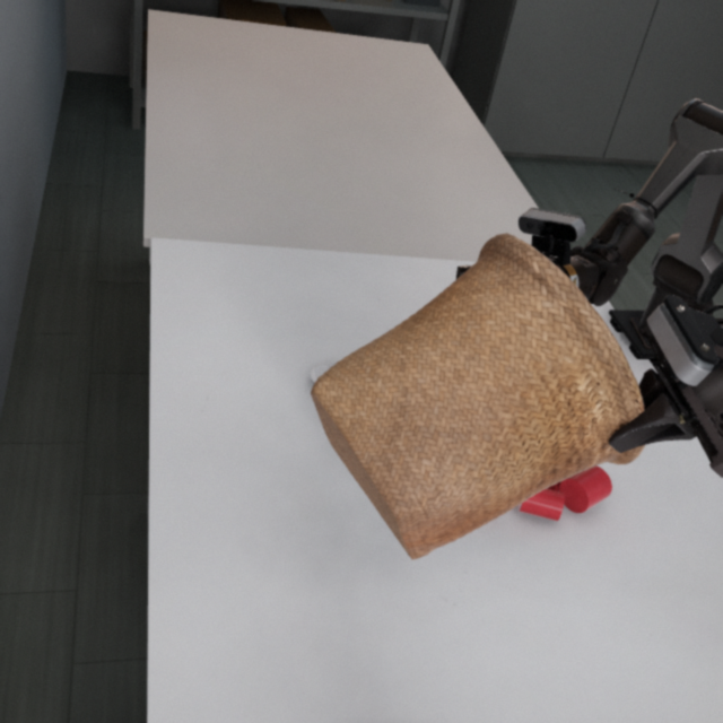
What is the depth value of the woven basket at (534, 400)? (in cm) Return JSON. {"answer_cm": 77.9}
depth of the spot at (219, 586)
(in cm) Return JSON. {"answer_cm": 95.9}
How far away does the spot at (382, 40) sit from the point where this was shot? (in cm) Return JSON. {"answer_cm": 254.2}
